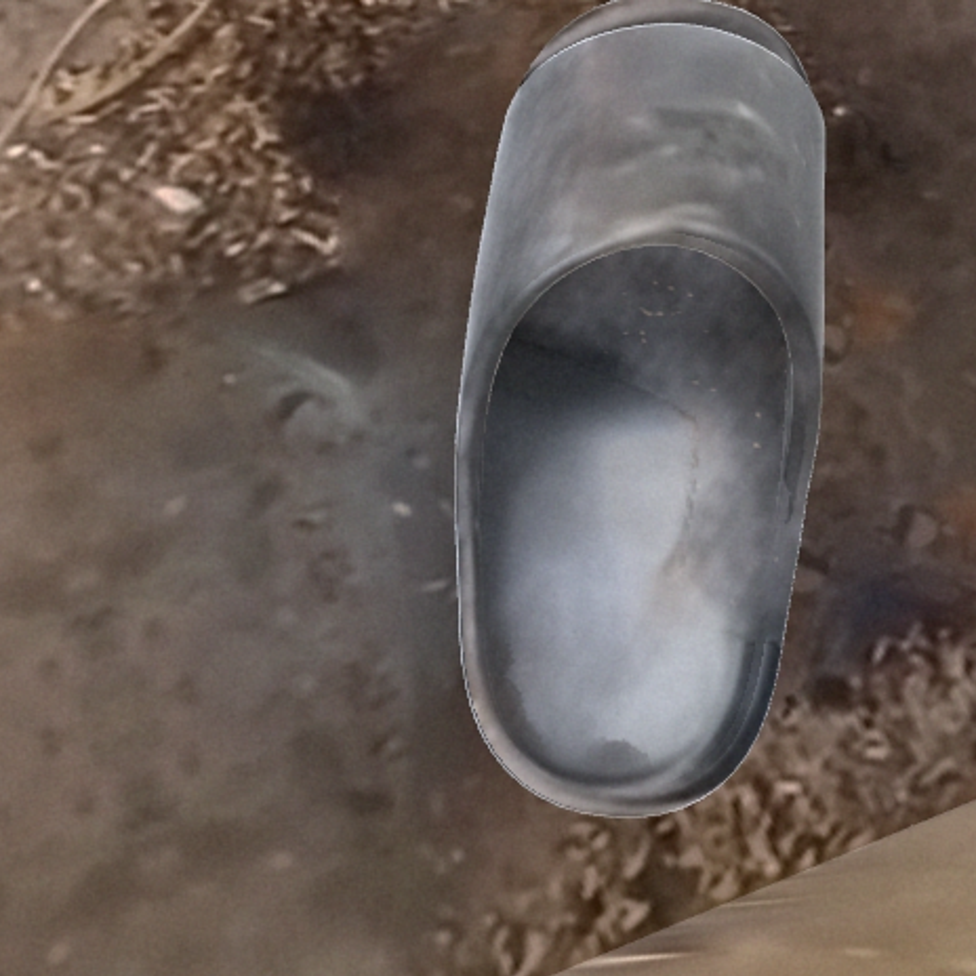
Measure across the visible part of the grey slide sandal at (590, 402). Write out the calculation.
True size ≈ 10.2 cm
Opposite edges: (460, 389), (820, 425)
Size in the image = √((820 − 460)² + (425 − 389)²) = 362 px
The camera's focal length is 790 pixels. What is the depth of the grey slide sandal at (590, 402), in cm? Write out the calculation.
Depth = focal length × true size ÷ size in the image = 790 × 10.2 ÷ 362 = 22.3 cm
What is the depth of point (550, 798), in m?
0.216
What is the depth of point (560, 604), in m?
0.231
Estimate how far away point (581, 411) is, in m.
0.247
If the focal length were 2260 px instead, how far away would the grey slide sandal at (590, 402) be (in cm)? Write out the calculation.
Depth = focal length × true size ÷ size in the image = 2260 × 10.2 ÷ 362 = 63.7 cm
